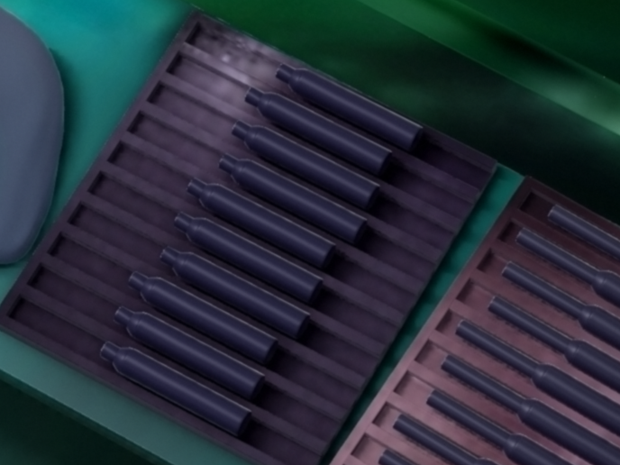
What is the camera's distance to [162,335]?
2931mm

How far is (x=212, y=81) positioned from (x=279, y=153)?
0.388ft

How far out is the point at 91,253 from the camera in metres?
3.004

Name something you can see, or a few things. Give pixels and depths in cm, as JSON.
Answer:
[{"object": "dark cylinder", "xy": [148, 368], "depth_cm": 291.8}]

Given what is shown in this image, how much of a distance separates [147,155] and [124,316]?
177mm

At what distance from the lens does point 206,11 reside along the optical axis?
10.244 feet

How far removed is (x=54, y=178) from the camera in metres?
3.042

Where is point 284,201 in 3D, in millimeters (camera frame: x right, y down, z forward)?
(-24, -29, 2988)

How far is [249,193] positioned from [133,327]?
184 mm

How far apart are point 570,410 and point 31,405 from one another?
1003 millimetres

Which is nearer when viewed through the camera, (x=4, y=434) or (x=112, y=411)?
(x=112, y=411)

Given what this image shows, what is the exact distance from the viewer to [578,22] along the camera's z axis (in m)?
3.107

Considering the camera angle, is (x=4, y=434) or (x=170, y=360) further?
(x=4, y=434)

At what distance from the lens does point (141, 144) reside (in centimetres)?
303.9

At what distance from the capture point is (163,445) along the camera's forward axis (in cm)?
293.6

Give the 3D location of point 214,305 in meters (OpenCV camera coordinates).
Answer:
(-0.088, 0.067, 2.970)

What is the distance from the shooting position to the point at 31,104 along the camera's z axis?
3.017 meters

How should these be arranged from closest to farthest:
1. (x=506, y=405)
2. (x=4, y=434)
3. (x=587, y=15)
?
(x=506, y=405), (x=587, y=15), (x=4, y=434)
